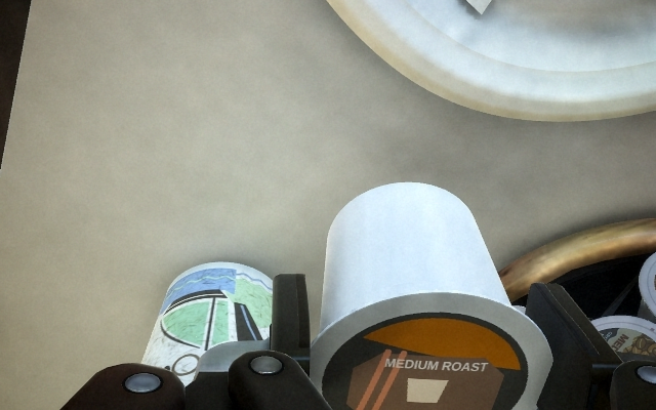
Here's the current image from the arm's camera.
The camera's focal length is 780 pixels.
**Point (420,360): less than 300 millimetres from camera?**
yes

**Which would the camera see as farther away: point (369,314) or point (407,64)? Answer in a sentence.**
Of point (369,314) and point (407,64), the more remote from the camera is point (407,64).

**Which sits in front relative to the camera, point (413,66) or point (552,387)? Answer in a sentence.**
Weighing point (413,66) against point (552,387) for camera distance, the nearer is point (552,387).

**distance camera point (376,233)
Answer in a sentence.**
The distance from the camera to point (376,233) is 164 millimetres.

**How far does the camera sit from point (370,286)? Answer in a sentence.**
Point (370,286) is at a depth of 151 millimetres.

